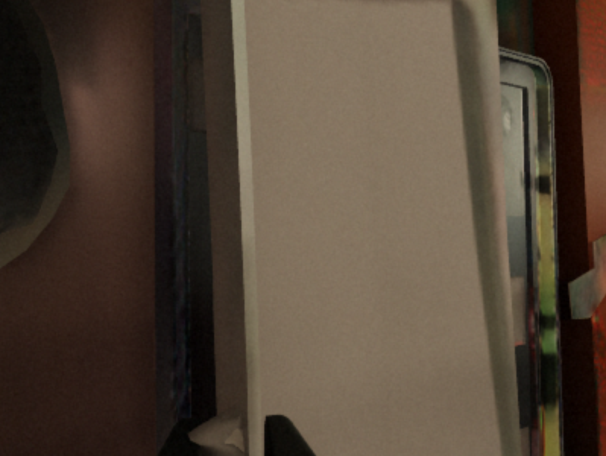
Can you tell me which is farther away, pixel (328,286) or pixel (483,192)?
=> pixel (483,192)
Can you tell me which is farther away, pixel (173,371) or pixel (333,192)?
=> pixel (333,192)
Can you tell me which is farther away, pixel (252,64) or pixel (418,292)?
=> pixel (418,292)
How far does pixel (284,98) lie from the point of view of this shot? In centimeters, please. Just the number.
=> 17.6
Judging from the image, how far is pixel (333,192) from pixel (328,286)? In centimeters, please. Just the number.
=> 2.3
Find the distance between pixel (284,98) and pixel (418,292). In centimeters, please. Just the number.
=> 7.6
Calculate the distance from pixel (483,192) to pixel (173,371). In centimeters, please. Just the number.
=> 12.7
